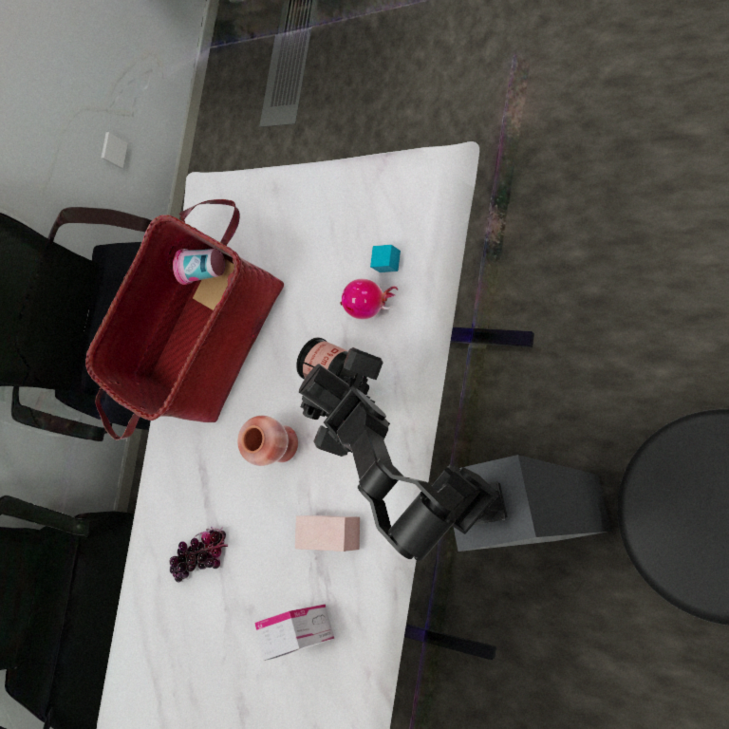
Please check if the light pink block's width goes beyond 0.04 meters. (yes/no) Yes
